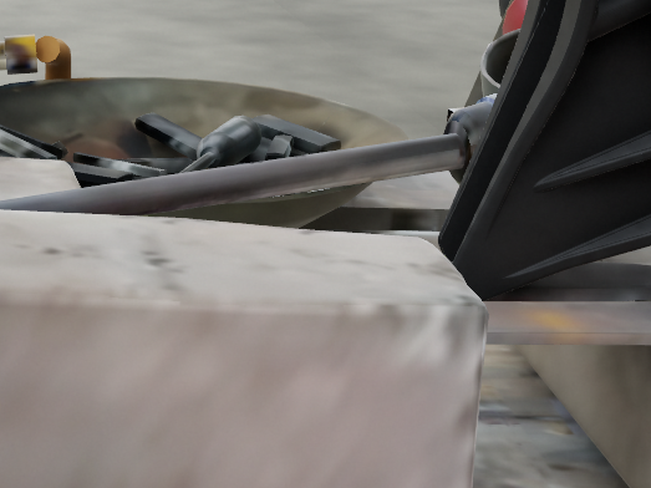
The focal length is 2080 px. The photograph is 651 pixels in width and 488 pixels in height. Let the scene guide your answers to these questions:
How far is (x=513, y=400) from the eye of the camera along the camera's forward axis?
65.8cm

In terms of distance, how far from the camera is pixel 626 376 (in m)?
0.578

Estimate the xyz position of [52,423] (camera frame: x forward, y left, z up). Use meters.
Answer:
(0.426, 0.056, -0.037)

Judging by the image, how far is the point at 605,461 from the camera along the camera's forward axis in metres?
0.615

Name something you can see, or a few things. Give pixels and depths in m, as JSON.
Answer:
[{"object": "flat steel bar", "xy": [569, 314], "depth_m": 0.541}]

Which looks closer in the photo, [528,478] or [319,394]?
[319,394]

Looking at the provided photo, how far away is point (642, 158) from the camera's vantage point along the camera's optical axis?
1.743 feet

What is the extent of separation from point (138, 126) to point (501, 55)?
0.501 feet

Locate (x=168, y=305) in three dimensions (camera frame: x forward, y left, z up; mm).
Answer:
(425, 32, -13)

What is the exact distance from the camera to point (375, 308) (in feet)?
1.423

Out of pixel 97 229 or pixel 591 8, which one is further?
pixel 591 8

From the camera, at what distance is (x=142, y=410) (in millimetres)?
429

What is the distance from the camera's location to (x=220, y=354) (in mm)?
429

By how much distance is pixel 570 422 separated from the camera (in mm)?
643

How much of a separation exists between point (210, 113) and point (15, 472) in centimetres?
46.4

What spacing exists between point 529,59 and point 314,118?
31.2 centimetres

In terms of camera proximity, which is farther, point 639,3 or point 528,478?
point 528,478

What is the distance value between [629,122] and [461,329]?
0.401 feet
